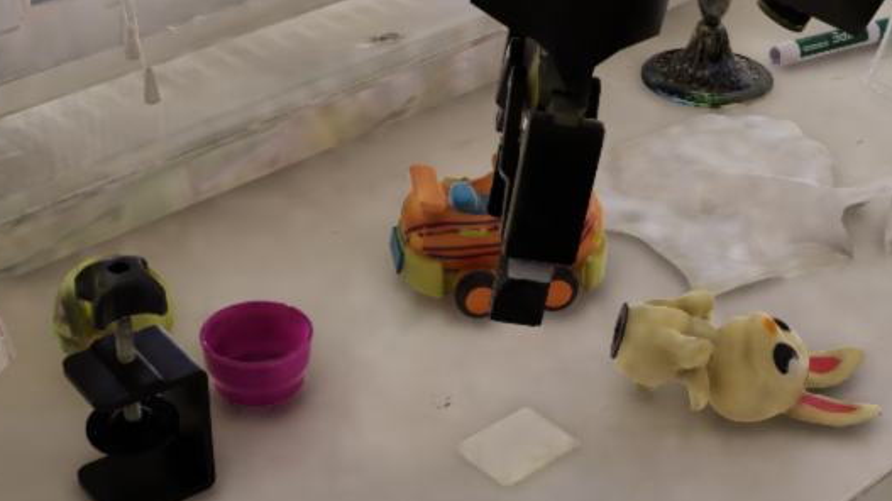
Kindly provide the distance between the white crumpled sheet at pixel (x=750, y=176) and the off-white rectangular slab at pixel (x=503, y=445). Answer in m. 0.286 m
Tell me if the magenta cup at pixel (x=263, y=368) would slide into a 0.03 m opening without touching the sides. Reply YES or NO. NO
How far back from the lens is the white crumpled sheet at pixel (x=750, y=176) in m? 1.025 m
